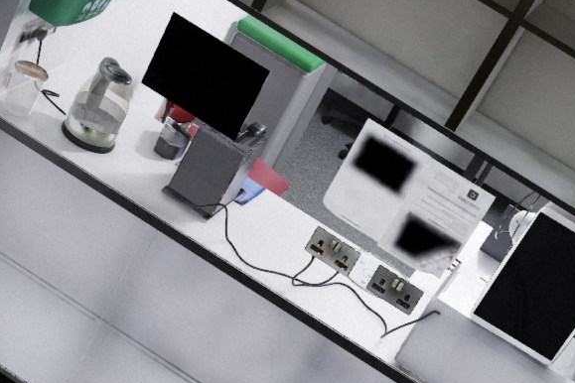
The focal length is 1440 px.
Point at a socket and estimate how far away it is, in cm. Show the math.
Position in the image: (329, 255)
Edges: (310, 237), (354, 265)
Size in pixels = √((354 - 310)² + (265 - 237)²) = 52 px
Real size ≈ 14.5 cm
Depth = focal length · real size / size in pixels = 1440 · 14.5 / 52 = 401.5 cm
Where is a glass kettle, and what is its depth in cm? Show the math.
Position in the image: (84, 123)
Edges: (81, 148), (121, 68)
Size in pixels = √((121 - 81)² + (148 - 68)²) = 89 px
Real size ≈ 26.4 cm
Depth = focal length · real size / size in pixels = 1440 · 26.4 / 89 = 427.1 cm
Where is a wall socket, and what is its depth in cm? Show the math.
Position in the image: (400, 301)
Edges: (372, 276), (416, 304)
Size in pixels = √((416 - 372)² + (304 - 276)²) = 52 px
Real size ≈ 14.6 cm
Depth = focal length · real size / size in pixels = 1440 · 14.6 / 52 = 404.3 cm
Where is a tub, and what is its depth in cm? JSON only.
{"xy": [21, 100], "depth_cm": 428.4}
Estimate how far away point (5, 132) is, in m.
4.275
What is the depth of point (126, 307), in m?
4.369
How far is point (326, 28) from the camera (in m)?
3.980
